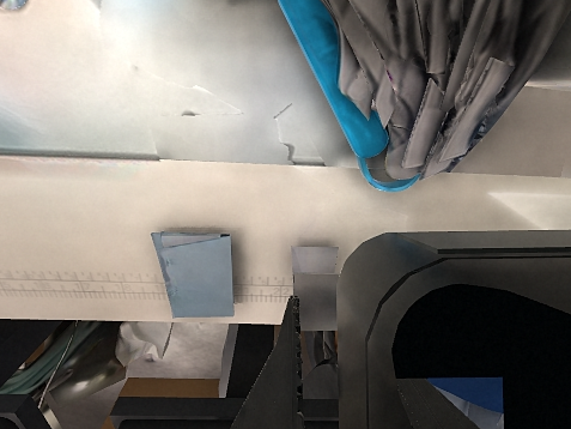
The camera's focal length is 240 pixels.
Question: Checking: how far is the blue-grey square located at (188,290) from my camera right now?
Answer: ~148 millimeters

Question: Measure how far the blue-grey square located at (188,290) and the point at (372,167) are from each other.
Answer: ~127 millimeters

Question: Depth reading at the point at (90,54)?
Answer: ~92 millimeters

